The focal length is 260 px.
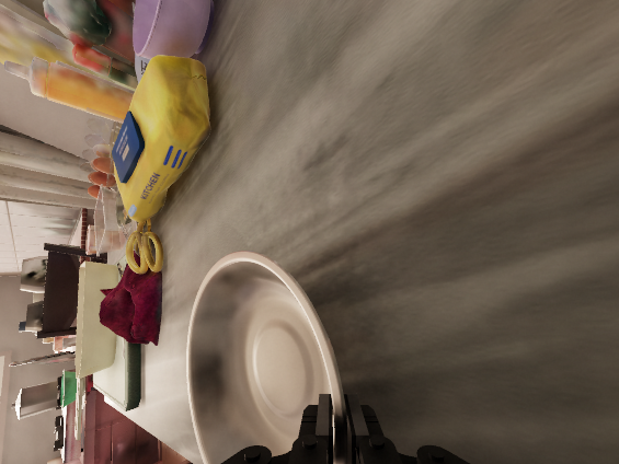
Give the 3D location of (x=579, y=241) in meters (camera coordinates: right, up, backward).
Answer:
(0.107, -0.004, -0.095)

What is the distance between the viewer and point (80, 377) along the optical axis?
1.694 ft

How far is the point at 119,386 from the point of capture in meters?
0.506

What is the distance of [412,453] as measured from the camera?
0.133 m

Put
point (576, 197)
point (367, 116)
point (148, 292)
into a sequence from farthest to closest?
point (148, 292), point (367, 116), point (576, 197)

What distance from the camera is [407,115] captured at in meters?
0.154

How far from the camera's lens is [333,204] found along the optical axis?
0.623 ft

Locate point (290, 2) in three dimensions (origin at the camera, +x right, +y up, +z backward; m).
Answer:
(-0.015, 0.210, -0.248)

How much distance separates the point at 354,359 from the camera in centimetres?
16.5

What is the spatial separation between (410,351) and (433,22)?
18.7cm

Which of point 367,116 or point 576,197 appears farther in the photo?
point 367,116

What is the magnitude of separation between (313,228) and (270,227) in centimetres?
5.8

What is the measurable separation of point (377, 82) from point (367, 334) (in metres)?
0.164

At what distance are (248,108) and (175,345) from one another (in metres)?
0.343

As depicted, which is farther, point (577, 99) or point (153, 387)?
point (153, 387)

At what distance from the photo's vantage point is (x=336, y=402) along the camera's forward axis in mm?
109

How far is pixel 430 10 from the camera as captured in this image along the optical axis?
0.150 metres

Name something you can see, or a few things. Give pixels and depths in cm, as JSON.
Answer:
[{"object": "small bottle", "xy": [104, 67], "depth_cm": 48.0}, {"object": "cutting board", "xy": [115, 387], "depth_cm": 53.1}, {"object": "yellow kitchen wipes pack", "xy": [164, 147], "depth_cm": 34.3}, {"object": "maroon cloth", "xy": [138, 308], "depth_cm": 43.3}, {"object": "sauce bottle", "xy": [111, 103], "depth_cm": 49.4}, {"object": "cream container", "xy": [95, 346], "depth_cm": 52.2}]
